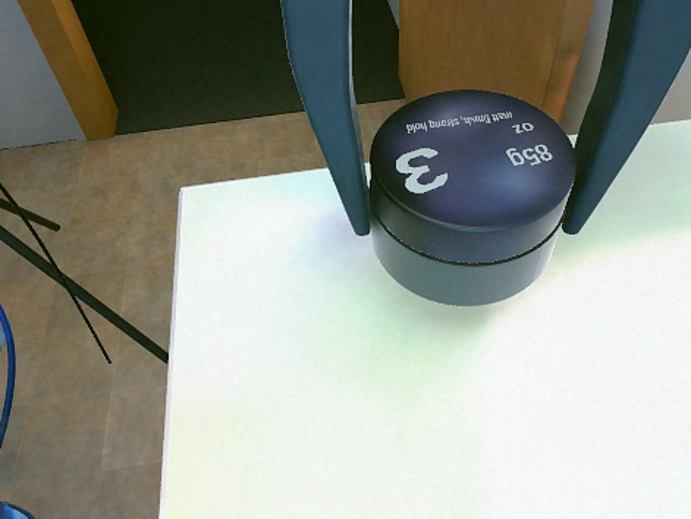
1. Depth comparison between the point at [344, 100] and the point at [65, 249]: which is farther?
the point at [65, 249]
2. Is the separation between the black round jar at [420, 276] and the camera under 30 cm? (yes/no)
yes
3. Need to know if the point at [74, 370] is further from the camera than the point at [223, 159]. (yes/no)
no
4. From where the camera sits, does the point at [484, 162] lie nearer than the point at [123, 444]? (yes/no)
yes
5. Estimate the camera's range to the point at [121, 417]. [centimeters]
119.2 cm
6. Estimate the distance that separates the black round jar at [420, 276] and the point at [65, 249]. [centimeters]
147.7 cm
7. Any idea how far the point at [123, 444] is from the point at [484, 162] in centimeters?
113.9 cm
